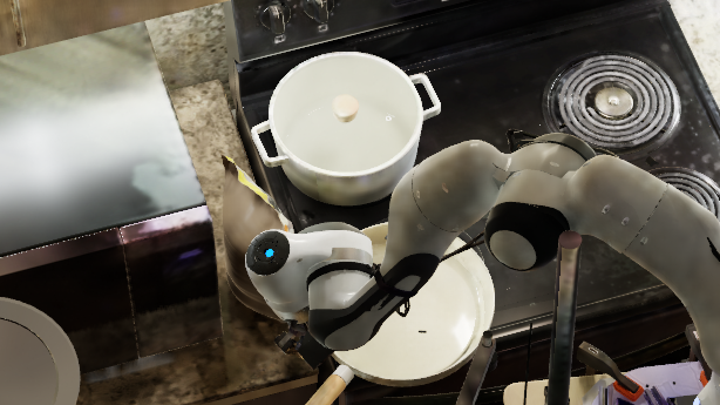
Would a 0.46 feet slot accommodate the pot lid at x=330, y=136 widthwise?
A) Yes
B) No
B)
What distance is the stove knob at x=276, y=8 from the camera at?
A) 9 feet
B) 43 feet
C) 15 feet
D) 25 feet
C)
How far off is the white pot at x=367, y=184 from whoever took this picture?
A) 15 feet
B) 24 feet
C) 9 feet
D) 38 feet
A)
